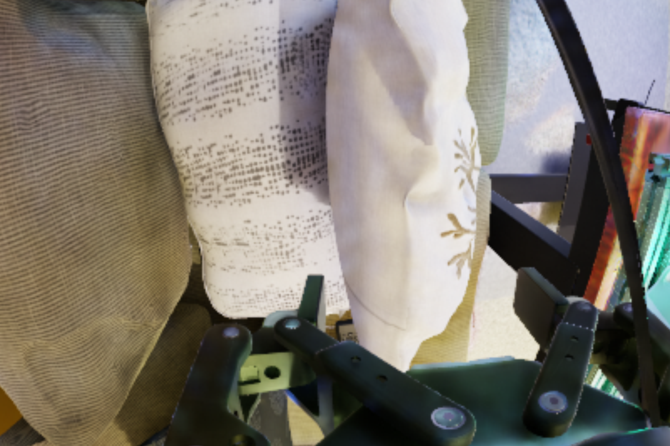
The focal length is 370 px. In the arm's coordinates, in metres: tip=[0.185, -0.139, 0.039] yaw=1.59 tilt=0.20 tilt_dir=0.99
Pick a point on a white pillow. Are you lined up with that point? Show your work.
White pillow: pixel (396, 96)
Going straight down, the gripper lands at: (379, 214)
Offset right in the picture ≈ 0.006 m
Offset up in the picture ≈ 0.078 m
Picture right, in the arm's axes = (cos(yaw), sin(yaw)) = (cos(1.59), sin(1.59)) = (-0.019, 1.000)
Picture up, in the arm's axes = (-sin(yaw), cos(yaw)) = (-1.000, -0.019)
Move = offset right × picture right + offset up × picture up = 0.006 × (-0.019, 1.000) + 0.078 × (-1.000, -0.019) = (-0.078, 0.005) m
Target = tip + move = (0.185, -0.139) + (-0.078, 0.005) = (0.107, -0.134) m
Length of the move = √((-0.078)² + 0.005²) = 0.078 m
Lined up (within 0.02 m)? 0.078 ≥ 0.02, so no
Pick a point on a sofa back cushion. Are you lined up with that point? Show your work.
Sofa back cushion: pixel (67, 219)
Going straight down, the gripper lands at: (379, 214)
Offset right in the picture ≈ -0.301 m
Offset up in the picture ≈ -0.030 m
Picture right, in the arm's axes = (cos(yaw), sin(yaw)) = (cos(1.59), sin(1.59)) = (-0.019, 1.000)
Picture up, in the arm's axes = (-sin(yaw), cos(yaw)) = (-1.000, -0.019)
Move = offset right × picture right + offset up × picture up = -0.301 × (-0.019, 1.000) + (-0.030) × (-1.000, -0.019) = (0.036, -0.300) m
Target = tip + move = (0.185, -0.139) + (0.036, -0.300) = (0.221, -0.439) m
Length of the move = √(0.036² + (-0.300)²) = 0.302 m
Lined up (within 0.02 m)? 0.302 ≥ 0.02, so no
